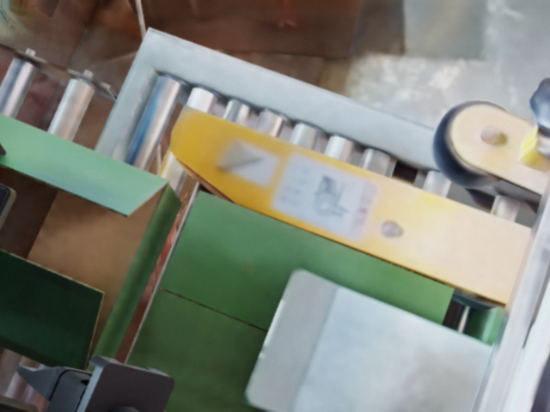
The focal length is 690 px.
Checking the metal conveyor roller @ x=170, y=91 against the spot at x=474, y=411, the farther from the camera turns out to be the metal conveyor roller @ x=170, y=91.
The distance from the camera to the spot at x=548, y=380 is 20 inches.
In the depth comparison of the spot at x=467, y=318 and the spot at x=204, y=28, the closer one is the spot at x=467, y=318.
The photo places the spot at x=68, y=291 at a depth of 22 inches.
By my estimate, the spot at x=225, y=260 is 24 inches from the camera.
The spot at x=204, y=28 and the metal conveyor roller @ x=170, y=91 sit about 28 inches from each other.
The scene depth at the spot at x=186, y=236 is 24 inches.
